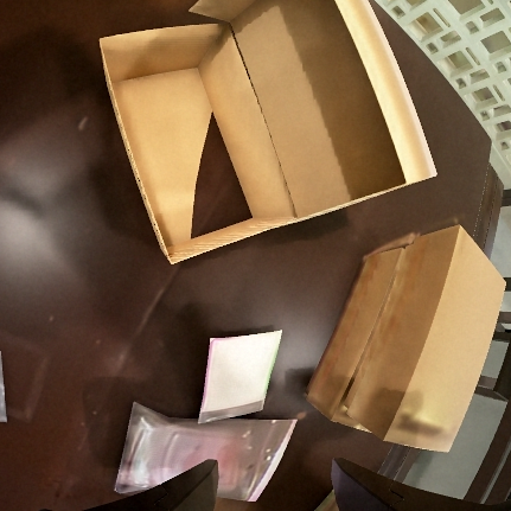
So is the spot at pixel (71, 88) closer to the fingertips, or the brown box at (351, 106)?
the brown box at (351, 106)
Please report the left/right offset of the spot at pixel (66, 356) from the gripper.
left by 125 mm
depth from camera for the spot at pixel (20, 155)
172 mm
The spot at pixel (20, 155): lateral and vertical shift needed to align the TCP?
left by 155 mm, then up by 140 mm
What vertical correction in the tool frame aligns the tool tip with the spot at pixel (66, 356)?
up by 17 mm
